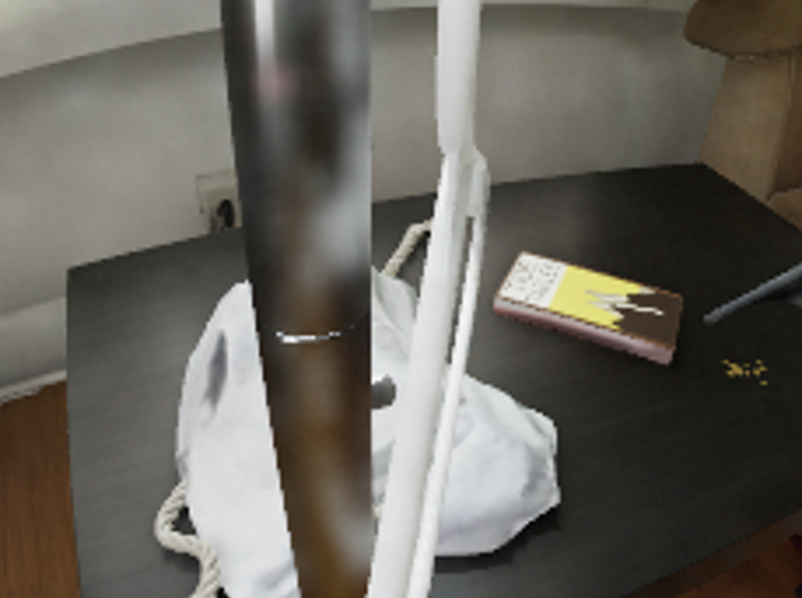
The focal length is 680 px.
I'd like the distance from the camera to the thick twisted rope at (x=187, y=543). Give it in mm.
I'd say 424 mm.

How long is the book at (x=562, y=299) at its longest point, in mm?
Roughly 172 mm.

Kindly provide the distance between the thick twisted rope at (x=187, y=543) and the book at (x=562, y=299). Give it in mm.
They're about 397 mm apart.

distance from camera to the book at (x=562, y=299), in mm?
Estimated at 618 mm.

